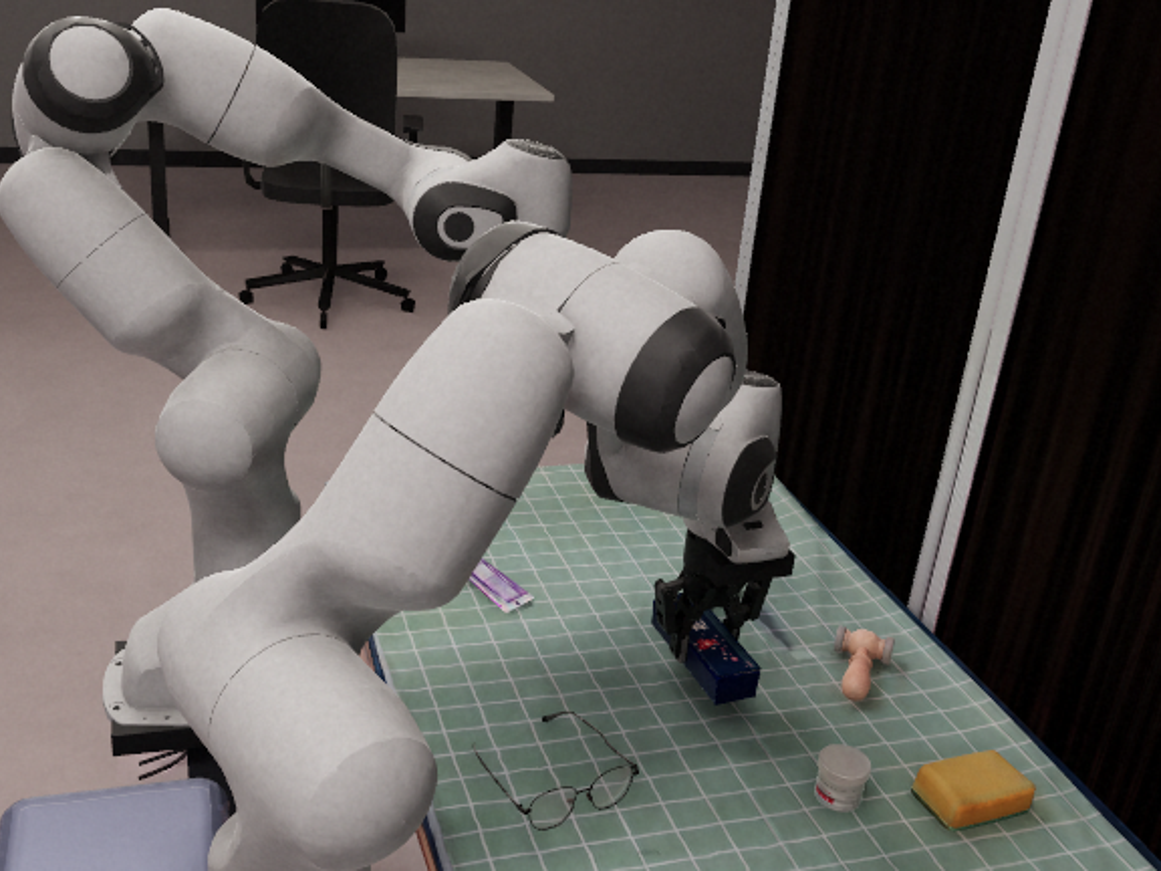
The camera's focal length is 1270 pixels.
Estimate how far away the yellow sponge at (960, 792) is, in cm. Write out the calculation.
Physical span ≈ 11.4 cm
Edges: (921, 802), (1025, 776)
Apparent span = √((1025 - 921)² + (802 - 776)²) = 107 px
Depth = focal length × physical span / apparent span = 1270 × 11.4 / 107 = 135.3 cm
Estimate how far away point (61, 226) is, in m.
1.15
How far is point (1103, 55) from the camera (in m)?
1.35
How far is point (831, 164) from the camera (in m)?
2.02
